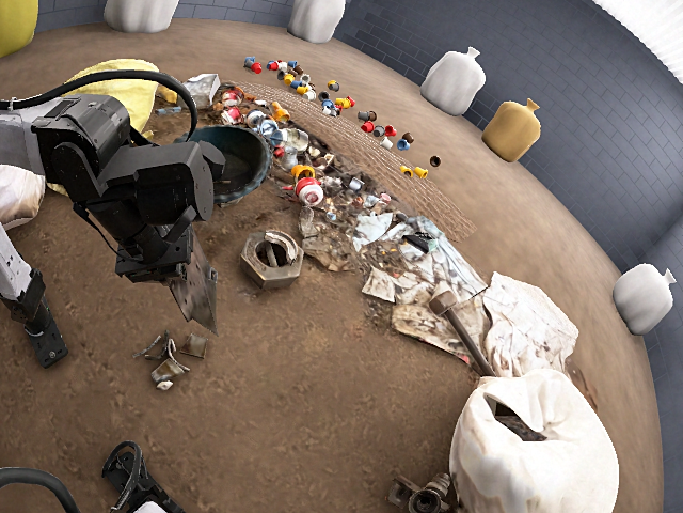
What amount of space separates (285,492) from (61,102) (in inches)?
25.37

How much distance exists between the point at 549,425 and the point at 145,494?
0.829 meters

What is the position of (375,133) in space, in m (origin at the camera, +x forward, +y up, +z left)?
(1.622, 0.688, -0.188)

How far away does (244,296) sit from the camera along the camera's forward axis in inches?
26.94

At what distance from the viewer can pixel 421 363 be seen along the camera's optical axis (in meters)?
0.768

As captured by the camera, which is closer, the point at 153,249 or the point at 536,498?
the point at 153,249

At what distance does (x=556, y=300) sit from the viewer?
139.2 cm

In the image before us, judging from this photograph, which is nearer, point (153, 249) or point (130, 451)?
point (153, 249)

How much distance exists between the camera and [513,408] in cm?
51.4

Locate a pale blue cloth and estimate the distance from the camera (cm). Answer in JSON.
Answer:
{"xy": [453, 278], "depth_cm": 104.8}

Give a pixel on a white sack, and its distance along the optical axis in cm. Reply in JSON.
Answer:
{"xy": [490, 447], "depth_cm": 40.7}

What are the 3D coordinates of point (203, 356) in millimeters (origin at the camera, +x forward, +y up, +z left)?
(545, -197, 273)

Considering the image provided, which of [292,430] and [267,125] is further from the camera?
[267,125]

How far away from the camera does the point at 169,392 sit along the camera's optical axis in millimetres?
475

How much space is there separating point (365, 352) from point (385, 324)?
115 mm

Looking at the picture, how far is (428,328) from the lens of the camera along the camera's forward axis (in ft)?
2.748

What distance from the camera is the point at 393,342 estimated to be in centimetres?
77.8

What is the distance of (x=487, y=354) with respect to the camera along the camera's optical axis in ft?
2.868

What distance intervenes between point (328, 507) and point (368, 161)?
1.195 meters
